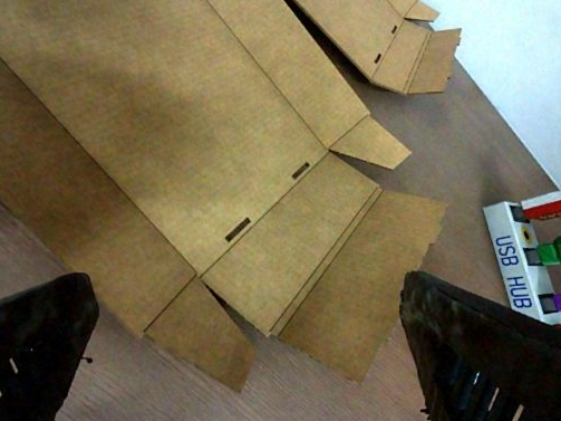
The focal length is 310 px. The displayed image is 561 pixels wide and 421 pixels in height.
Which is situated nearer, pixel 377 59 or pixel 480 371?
pixel 480 371

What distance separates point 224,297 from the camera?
19.6 centimetres

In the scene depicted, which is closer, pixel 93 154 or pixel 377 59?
pixel 93 154

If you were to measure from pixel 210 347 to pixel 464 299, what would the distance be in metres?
0.134

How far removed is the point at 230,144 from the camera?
0.793ft

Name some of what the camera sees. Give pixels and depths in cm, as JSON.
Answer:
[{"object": "cardboard lid", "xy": [361, 22], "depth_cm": 39.9}, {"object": "usb stick", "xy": [535, 210], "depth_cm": 36.6}]

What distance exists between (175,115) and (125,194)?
2.81 inches

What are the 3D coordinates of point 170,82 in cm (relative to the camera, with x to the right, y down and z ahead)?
(-8.3, -9.6, 23.1)

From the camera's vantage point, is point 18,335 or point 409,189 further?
point 409,189

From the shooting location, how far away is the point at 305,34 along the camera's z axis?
11.35 inches

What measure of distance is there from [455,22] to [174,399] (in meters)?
0.620

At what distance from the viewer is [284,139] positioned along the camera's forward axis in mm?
272

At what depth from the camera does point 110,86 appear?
208mm

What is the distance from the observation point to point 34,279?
0.524 ft

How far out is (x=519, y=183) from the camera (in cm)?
50.3

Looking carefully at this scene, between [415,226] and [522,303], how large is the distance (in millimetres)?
244

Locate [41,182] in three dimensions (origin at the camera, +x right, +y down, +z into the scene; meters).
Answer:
(-0.121, -0.014, 0.156)

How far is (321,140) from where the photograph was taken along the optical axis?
0.964 ft
